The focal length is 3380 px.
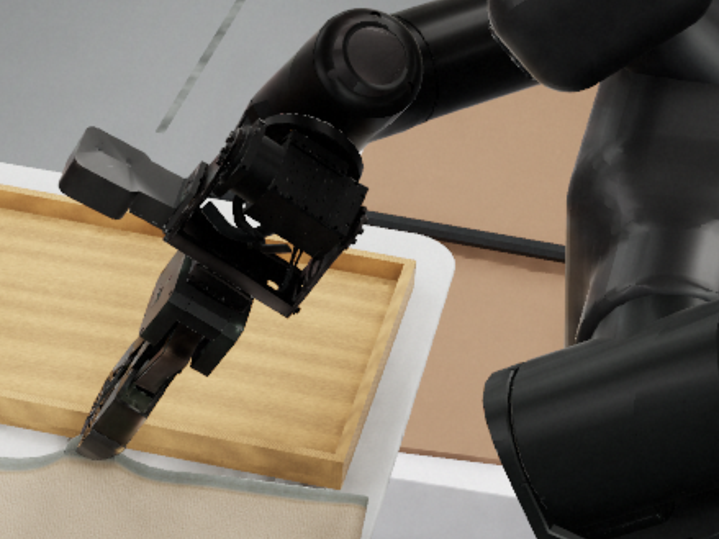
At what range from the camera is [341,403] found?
8.040 feet

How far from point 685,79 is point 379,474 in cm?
69.8

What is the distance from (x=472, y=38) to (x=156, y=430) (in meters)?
0.379

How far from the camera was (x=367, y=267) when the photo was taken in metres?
2.581

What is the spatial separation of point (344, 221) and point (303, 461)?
0.926 feet

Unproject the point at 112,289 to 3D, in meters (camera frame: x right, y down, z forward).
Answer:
(-0.186, 0.015, 2.546)

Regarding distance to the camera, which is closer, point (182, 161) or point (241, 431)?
point (241, 431)

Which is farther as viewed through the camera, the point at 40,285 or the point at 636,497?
the point at 40,285

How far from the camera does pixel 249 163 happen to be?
6.989ft

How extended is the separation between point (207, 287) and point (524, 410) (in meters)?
0.578

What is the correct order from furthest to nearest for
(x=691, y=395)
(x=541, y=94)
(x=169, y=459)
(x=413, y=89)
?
(x=541, y=94) > (x=169, y=459) > (x=413, y=89) > (x=691, y=395)

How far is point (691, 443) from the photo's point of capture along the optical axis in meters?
1.601

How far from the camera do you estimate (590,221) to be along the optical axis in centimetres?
172.3

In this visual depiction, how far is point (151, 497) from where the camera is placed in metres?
2.294

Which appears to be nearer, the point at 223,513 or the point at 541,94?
the point at 223,513

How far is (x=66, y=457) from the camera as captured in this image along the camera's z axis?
2299 mm

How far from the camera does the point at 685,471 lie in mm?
1612

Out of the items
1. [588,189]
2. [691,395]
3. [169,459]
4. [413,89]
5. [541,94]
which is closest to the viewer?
[691,395]

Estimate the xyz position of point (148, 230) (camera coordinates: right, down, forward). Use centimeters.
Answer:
(-16.3, -3.0, 260.6)

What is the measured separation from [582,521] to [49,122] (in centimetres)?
259.6

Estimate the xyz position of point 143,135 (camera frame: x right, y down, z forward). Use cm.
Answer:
(-26.7, -16.6, 417.1)

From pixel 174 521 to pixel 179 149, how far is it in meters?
1.894

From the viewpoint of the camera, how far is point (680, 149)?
1.714m
